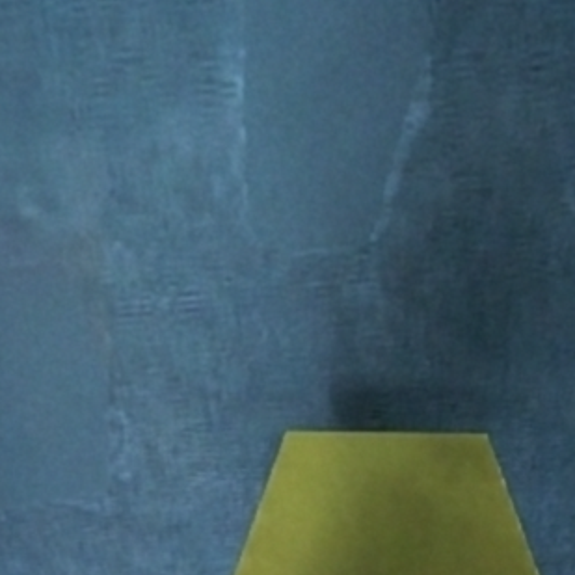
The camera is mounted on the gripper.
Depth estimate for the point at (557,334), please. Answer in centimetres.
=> It's about 19.2 cm away.
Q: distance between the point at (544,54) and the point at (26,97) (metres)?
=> approx 0.213 m
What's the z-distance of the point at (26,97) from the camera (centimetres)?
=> Approximately 21.0 cm.
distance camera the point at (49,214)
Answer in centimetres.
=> Depth: 22.1 cm.
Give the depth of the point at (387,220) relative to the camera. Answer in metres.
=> Estimated at 0.195 m.
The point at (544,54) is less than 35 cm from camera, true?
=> Yep
